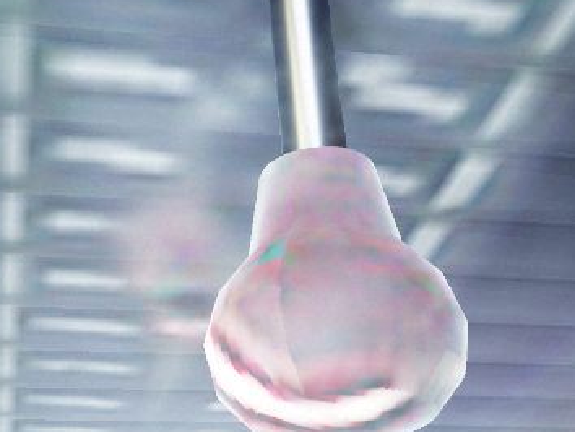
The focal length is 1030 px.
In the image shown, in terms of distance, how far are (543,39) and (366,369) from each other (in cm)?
7.4

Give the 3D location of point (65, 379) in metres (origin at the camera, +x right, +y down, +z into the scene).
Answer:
(-0.053, 0.039, 0.244)

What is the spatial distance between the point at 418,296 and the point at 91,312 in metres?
0.126

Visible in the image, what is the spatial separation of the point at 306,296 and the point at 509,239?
11.2 centimetres

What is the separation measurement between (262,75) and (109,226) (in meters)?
0.049

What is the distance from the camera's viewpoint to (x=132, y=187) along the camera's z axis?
0.177 metres

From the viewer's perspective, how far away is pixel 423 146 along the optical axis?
17.7 centimetres

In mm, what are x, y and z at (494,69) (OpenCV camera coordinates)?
(32, -23, 160)

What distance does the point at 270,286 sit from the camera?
10.4 cm

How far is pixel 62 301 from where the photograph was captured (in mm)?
211

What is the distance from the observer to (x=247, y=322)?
0.342 ft

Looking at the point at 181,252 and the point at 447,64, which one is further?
the point at 181,252

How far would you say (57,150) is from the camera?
16.6cm

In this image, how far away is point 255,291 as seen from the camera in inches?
4.14

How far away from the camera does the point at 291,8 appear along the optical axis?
0.132 meters

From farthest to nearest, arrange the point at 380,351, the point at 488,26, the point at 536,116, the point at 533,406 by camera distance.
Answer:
the point at 533,406 → the point at 536,116 → the point at 488,26 → the point at 380,351

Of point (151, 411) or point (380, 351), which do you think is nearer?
point (380, 351)
